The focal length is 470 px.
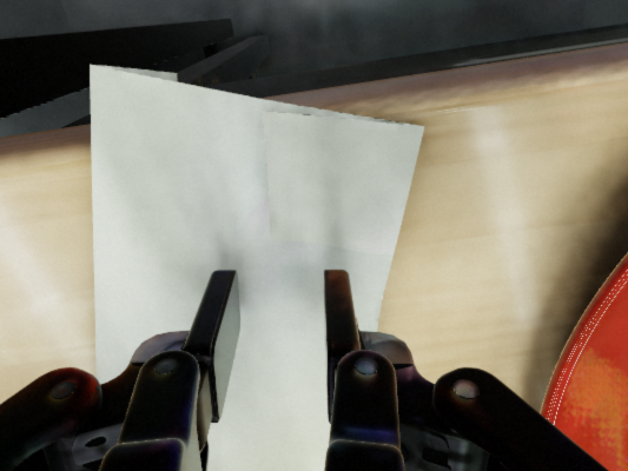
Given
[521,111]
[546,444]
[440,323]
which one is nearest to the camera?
[546,444]

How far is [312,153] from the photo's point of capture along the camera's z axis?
129 millimetres

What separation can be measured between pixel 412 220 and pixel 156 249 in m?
0.08

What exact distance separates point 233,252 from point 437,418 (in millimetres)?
77

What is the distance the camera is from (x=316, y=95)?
152 millimetres

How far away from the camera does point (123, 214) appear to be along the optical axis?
139mm

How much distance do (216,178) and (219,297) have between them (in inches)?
1.37

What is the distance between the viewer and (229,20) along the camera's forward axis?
971 millimetres

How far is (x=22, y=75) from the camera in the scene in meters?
0.26

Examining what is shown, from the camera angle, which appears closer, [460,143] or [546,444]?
[546,444]

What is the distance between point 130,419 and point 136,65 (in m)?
0.41

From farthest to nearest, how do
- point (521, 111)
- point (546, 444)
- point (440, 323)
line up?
1. point (440, 323)
2. point (521, 111)
3. point (546, 444)

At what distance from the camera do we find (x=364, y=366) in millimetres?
95

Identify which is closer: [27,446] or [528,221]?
[27,446]

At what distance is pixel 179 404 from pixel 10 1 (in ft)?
4.03

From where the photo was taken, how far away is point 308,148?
5.05 inches

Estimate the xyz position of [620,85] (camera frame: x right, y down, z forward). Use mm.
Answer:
(86, -42, 129)

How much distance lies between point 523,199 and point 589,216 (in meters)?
0.02

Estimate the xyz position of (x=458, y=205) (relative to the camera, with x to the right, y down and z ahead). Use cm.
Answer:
(4.5, -1.0, 14.4)

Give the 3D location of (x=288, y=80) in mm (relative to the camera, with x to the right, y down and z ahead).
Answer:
(-15, -91, 264)

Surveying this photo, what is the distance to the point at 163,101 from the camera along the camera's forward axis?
12.4cm

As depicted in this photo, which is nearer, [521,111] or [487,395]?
[487,395]

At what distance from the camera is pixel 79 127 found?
0.536ft
